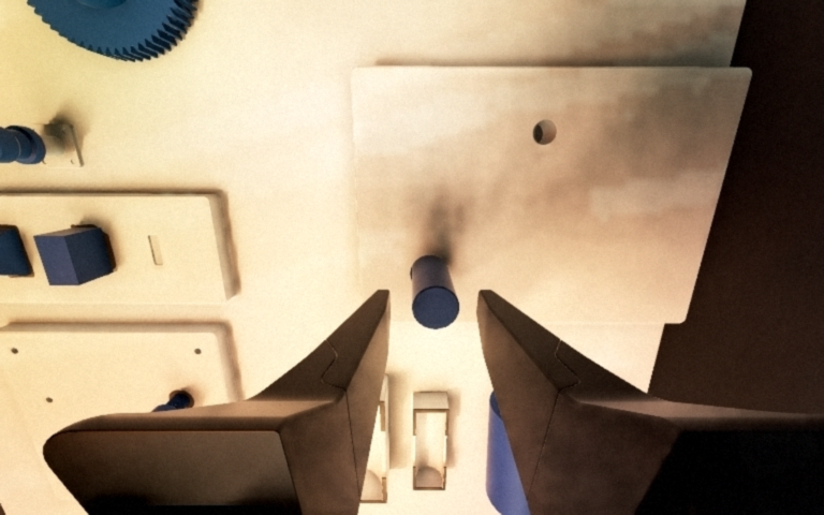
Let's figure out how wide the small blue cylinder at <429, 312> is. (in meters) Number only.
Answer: 0.015
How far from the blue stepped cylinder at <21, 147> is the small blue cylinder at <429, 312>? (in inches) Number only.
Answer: 6.5
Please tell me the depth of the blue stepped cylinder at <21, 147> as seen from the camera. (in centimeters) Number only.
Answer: 12.4
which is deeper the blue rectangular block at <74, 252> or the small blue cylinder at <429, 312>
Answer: blue rectangular block
